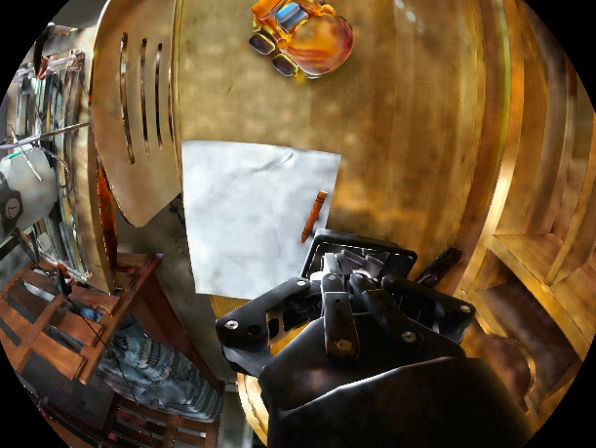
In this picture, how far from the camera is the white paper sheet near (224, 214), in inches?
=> Looks like 12.2 inches.
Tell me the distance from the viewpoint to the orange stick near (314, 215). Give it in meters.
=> Looks like 0.310 meters.
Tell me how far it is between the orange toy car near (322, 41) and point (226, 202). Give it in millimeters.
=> approx 239 millimeters
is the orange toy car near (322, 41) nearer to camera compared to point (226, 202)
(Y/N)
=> Y.
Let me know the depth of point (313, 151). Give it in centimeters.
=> Close to 27.3 centimeters.
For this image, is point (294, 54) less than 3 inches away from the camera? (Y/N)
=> N.
